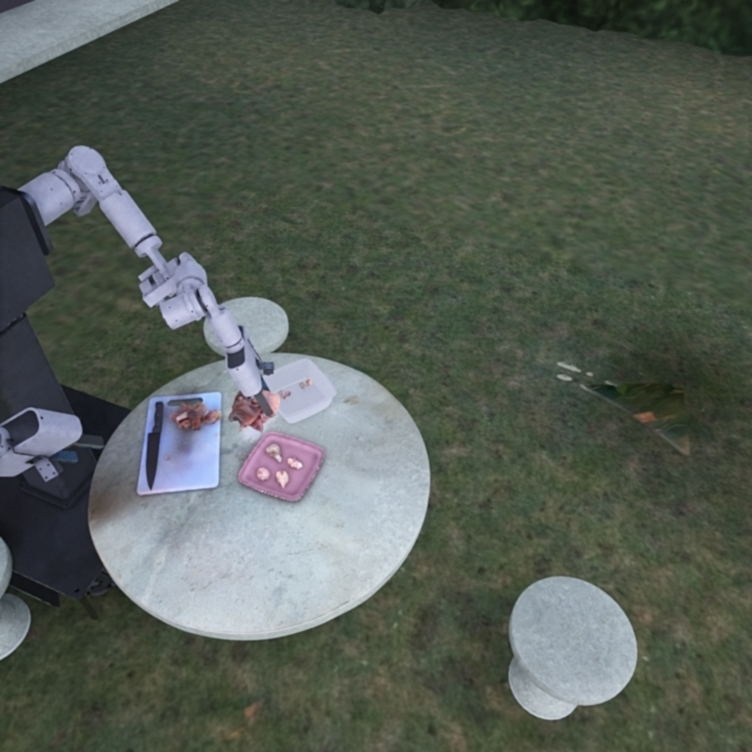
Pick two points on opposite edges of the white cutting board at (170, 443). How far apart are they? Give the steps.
Actual size: about 18.9 cm
Edge pixels: (144, 442), (219, 445)
Apparent size = sqrt((219 - 144)^2 + (445 - 442)^2) = 75 px
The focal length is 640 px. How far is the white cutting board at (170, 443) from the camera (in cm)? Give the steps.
Depth = focal length * actual size / apparent size = 640 * 18.9 / 75 = 161.3 cm
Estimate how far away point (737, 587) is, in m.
1.973
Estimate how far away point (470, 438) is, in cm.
235.4
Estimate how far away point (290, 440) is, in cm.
160.8
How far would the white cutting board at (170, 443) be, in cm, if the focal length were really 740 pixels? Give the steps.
Depth = focal length * actual size / apparent size = 740 * 18.9 / 75 = 186.5 cm
